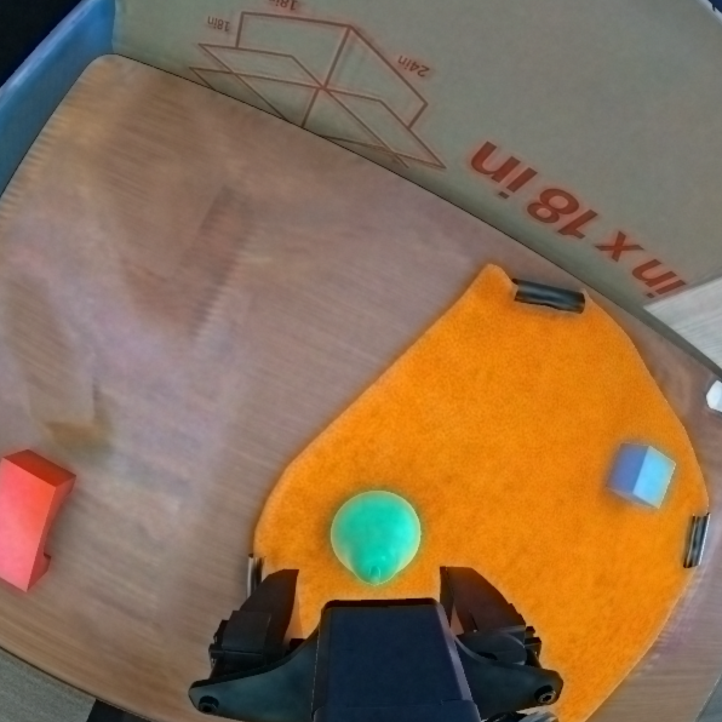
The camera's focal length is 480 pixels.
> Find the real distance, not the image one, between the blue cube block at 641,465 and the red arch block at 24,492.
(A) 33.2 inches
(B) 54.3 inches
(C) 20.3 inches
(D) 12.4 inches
(D)
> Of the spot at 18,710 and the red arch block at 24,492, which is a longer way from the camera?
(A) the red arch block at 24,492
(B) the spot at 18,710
(B)
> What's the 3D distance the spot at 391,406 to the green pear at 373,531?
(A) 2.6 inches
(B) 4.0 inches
(A)
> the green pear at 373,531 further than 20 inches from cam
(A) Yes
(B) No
(B)
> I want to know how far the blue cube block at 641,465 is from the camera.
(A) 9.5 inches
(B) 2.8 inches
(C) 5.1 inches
(A)
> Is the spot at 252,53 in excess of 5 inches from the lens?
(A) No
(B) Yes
(B)
